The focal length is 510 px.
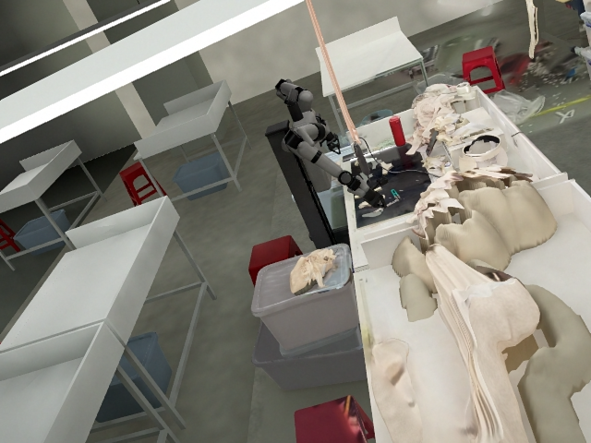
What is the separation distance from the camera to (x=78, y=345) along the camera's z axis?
2.45m

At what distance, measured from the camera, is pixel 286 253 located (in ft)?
10.21

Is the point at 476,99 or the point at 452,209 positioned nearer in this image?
the point at 452,209

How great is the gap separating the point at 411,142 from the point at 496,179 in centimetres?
95.9

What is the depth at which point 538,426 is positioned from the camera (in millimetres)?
1332

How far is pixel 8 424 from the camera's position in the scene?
7.426 ft

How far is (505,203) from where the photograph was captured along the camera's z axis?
6.242ft

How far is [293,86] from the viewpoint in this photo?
2.81m

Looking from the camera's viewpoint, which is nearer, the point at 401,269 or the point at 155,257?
the point at 401,269

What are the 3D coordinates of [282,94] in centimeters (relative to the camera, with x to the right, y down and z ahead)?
(-7.8, -73.6, 295.8)

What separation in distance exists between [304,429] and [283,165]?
53.48 inches

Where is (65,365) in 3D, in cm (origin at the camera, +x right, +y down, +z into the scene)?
(-112.3, 70.0, 248.7)

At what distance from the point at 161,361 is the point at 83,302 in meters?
0.61

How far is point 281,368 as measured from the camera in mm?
2673

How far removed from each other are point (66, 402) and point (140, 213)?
172.0 centimetres

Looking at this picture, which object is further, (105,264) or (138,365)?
(105,264)

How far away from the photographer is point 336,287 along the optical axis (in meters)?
2.38
